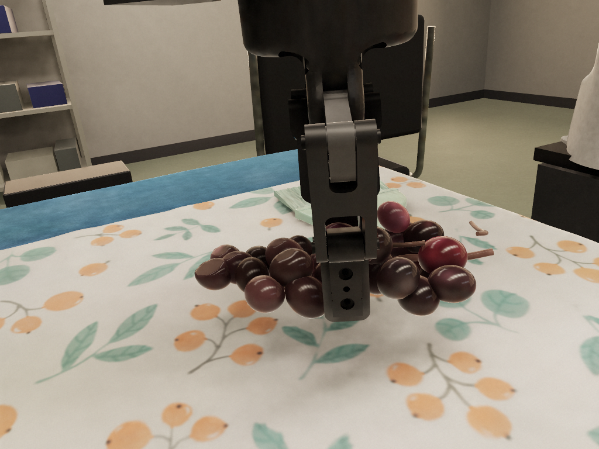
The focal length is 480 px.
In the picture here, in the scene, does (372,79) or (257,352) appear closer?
(257,352)

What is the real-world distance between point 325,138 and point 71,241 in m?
0.367

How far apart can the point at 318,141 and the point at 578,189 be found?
0.481 metres

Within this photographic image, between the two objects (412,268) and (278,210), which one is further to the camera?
(278,210)

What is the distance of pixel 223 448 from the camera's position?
21.6 centimetres

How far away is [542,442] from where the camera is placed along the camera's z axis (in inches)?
8.22

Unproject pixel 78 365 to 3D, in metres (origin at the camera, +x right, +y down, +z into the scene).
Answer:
(-0.129, 0.082, 0.280)

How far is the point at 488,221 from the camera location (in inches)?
16.55

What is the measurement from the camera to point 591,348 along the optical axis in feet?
0.862

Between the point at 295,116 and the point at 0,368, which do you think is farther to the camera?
the point at 0,368

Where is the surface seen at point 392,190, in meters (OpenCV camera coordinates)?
(0.095, -0.035, 0.488)

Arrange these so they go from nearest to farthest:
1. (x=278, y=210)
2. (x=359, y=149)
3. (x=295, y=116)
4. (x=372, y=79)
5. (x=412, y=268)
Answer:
(x=359, y=149), (x=295, y=116), (x=412, y=268), (x=278, y=210), (x=372, y=79)

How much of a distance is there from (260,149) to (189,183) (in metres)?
0.561

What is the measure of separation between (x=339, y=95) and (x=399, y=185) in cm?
36.1

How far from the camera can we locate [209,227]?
459 millimetres

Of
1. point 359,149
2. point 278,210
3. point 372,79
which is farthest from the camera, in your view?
point 372,79

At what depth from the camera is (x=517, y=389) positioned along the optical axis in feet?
0.783

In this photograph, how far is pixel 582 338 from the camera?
0.887ft

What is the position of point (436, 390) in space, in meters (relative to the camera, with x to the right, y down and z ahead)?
(0.069, 0.084, 0.242)

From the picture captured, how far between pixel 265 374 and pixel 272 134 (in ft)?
2.990

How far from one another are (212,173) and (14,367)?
1.253ft

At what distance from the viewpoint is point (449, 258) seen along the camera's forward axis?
23.9 centimetres

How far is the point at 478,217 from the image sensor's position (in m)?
0.431
